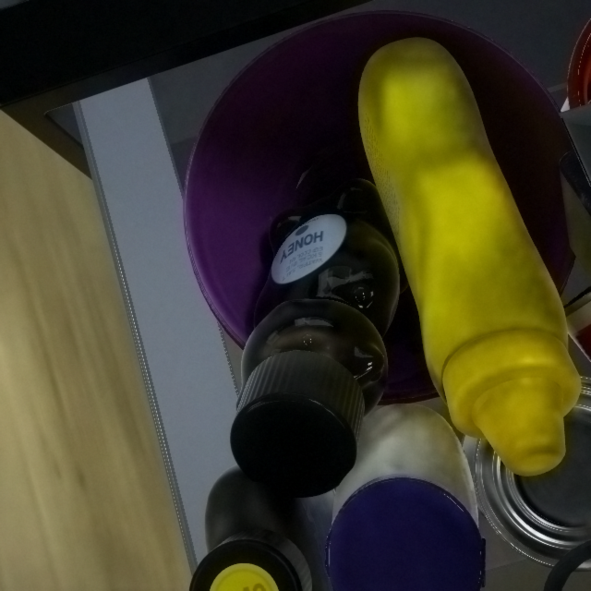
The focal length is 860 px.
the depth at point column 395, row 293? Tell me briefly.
Somewhere near 31.8cm.

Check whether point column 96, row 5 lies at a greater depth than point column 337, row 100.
No.

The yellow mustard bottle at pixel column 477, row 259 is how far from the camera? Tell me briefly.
Estimated at 25.7cm.

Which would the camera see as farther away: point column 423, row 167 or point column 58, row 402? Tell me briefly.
Point column 58, row 402 is farther.

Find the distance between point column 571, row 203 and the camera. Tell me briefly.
About 20.1cm.

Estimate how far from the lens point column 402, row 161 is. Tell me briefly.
The depth is 29.7cm.

